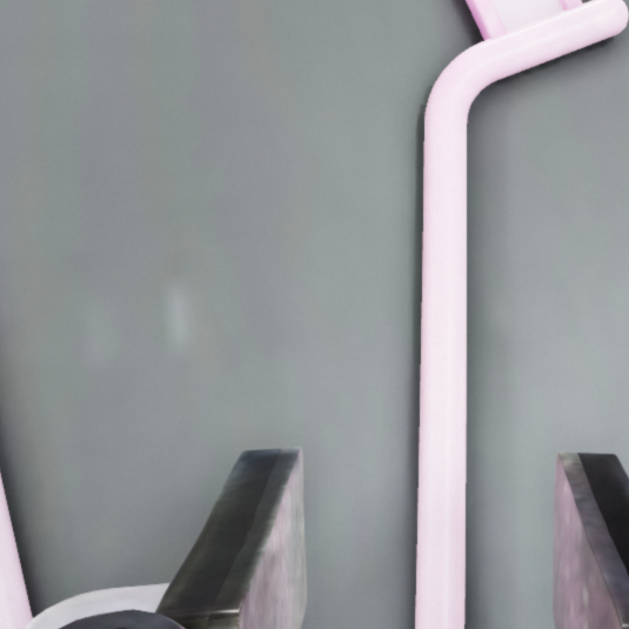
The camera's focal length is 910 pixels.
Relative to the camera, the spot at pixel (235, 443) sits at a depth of 15 centimetres.
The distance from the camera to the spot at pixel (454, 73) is 15 centimetres.
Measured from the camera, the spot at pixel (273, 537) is 9 centimetres away.
